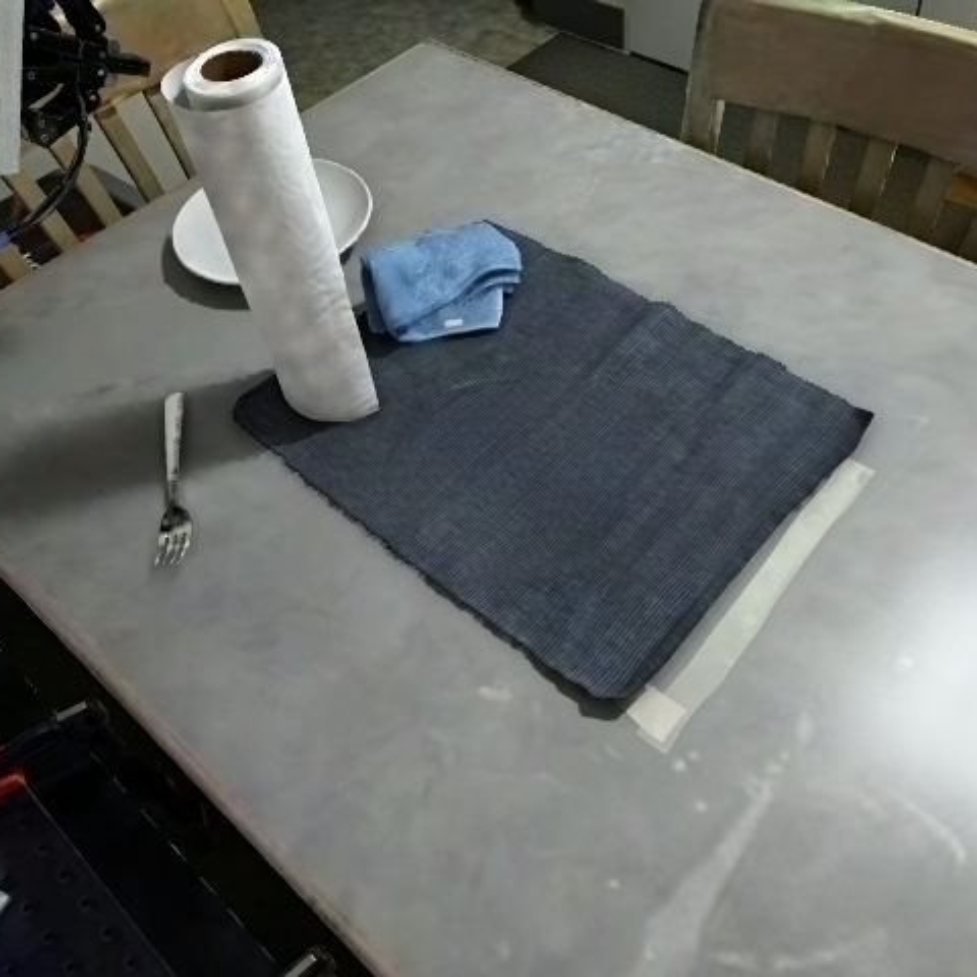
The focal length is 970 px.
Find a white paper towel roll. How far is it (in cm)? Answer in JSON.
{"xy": [265, 149], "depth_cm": 61.7}
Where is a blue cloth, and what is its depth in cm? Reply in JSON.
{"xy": [434, 279], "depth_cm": 86.4}
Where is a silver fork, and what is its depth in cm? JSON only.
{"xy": [174, 528], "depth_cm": 75.2}
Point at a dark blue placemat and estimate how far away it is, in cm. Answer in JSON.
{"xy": [695, 448], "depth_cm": 75.9}
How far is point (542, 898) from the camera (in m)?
0.567
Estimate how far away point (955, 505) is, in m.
0.717
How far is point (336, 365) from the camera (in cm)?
75.6
